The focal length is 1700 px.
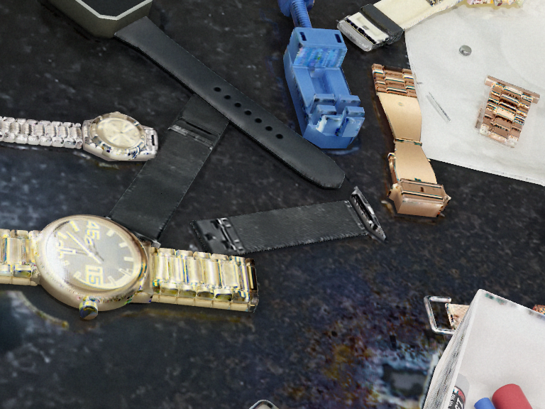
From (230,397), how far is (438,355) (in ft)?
0.340

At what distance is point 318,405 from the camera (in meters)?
0.708

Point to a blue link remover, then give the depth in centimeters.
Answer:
(330, 116), 81.0 centimeters

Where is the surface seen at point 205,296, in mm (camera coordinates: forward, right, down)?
(722, -29, 39)

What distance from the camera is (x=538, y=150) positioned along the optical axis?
861 millimetres

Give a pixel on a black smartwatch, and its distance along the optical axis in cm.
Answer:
(240, 113), 81.5 cm

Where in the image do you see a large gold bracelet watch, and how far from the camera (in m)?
(85, 255), 0.714 m

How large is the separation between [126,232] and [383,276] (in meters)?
0.123

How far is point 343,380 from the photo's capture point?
0.721m

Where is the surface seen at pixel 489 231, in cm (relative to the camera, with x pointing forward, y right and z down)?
(81.3, 10.4, 1.3)

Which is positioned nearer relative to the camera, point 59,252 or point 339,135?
point 59,252

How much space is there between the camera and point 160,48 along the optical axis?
0.832 meters

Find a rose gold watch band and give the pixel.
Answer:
[403, 118]

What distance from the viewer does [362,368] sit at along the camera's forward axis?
72.9 cm

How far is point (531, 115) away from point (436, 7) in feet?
0.264

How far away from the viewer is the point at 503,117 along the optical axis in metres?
0.866

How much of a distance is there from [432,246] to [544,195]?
8.1 centimetres

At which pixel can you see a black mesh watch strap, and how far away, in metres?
(270, 237), 0.766 metres

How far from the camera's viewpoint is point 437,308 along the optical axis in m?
0.767

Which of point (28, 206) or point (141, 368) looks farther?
point (28, 206)

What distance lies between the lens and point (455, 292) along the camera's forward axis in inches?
30.61

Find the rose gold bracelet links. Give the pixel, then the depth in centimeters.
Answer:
[512,114], 87.0 centimeters

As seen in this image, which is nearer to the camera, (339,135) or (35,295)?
(35,295)
